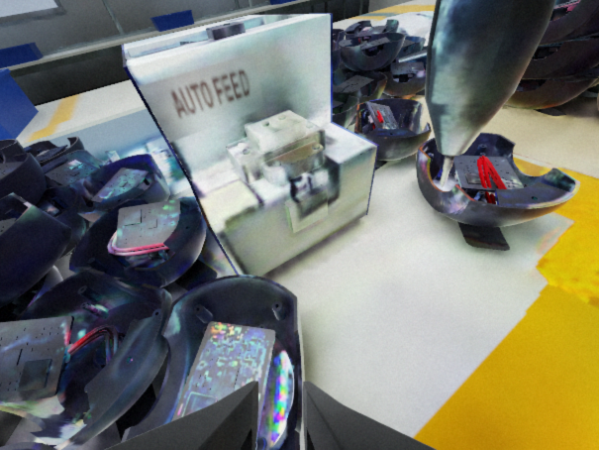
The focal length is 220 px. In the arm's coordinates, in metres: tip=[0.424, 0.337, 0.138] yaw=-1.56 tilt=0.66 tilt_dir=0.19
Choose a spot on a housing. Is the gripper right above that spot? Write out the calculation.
Housing: at (389, 44)
Going straight down, the gripper lands at: (296, 409)
Error right in the image: about 0.167 m
Error up in the image: about 0.417 m
Image right, in the arm's axes = (cos(yaw), sin(yaw)) = (cos(-1.56), sin(-1.56)) = (0.011, -1.000)
Image up, in the arm's axes = (-sin(yaw), cos(yaw)) = (1.000, 0.011)
Move = error right * image right + error up * image up = 0.167 * (0.011, -1.000) + 0.417 * (1.000, 0.011) = (0.419, -0.162) m
Goal = tip + move = (0.424, 0.337) + (0.419, -0.162) = (0.843, 0.175) m
Distance to move = sqrt(0.419^2 + (-0.162)^2) = 0.449 m
Lined up (within 0.02 m)? 0.449 >= 0.02, so no
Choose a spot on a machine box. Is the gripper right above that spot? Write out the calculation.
Machine box: at (260, 117)
Going straight down, the gripper lands at: (296, 409)
Error right in the image: about -0.009 m
Error up in the image: about 0.146 m
Image right, in the arm's axes = (cos(yaw), sin(yaw)) = (cos(-1.56), sin(-1.56)) = (0.011, -1.000)
Image up, in the arm's axes = (-sin(yaw), cos(yaw)) = (1.000, 0.011)
Move = error right * image right + error up * image up = -0.009 * (0.011, -1.000) + 0.146 * (1.000, 0.011) = (0.146, 0.011) m
Goal = tip + move = (0.424, 0.337) + (0.146, 0.011) = (0.570, 0.348) m
Distance to move = sqrt(0.146^2 + 0.011^2) = 0.146 m
Lined up (within 0.02 m)? 0.146 >= 0.02, so no
